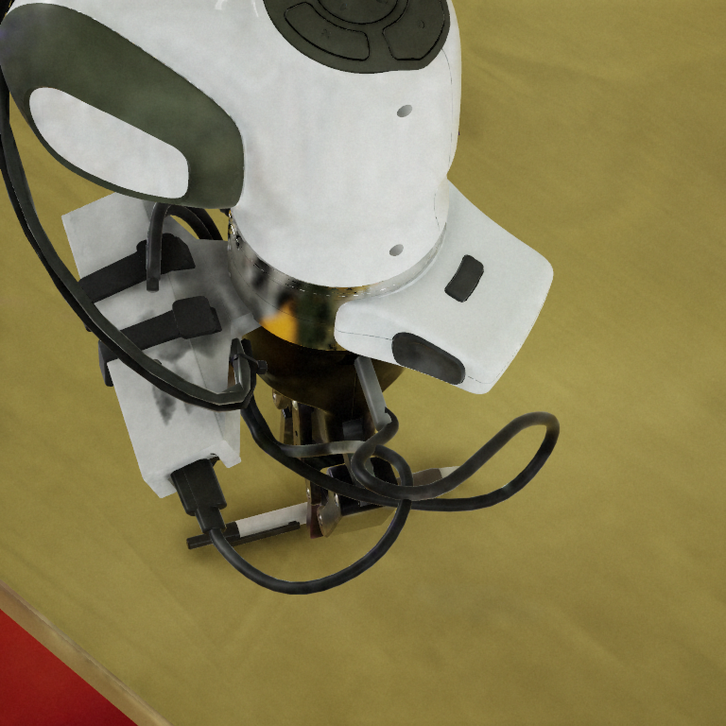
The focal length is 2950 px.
From the camera, how far is point (606, 417)? -> 1.41 m
Measure point (642, 456) to point (324, 575), straight line. -> 0.16 m
Estimate depth: point (3, 317). -> 1.43 m
Please report the distance between the lens and point (324, 575). -> 1.35 m
If I'm looking through this camera, how far away is point (657, 707)? -> 1.32 m
Find the real distance, not the image one, between point (606, 417) and point (657, 707). -> 0.16 m
How far into the scene is point (661, 284), counting from the camera? -> 1.45 m
If I'm looking through this camera, how far away is point (43, 182)? -> 1.47 m
